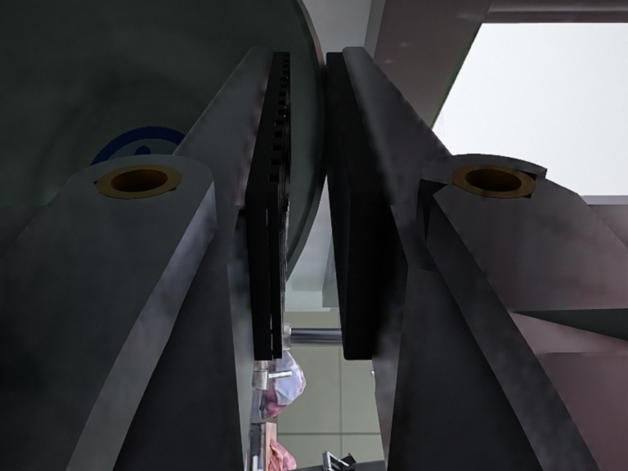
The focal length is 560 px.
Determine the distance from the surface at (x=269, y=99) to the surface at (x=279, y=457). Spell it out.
one thousand one hundred sixty-six millimetres
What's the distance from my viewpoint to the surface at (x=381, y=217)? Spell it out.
fifty-two millimetres
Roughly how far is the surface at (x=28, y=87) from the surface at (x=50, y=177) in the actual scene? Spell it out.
twenty-four millimetres
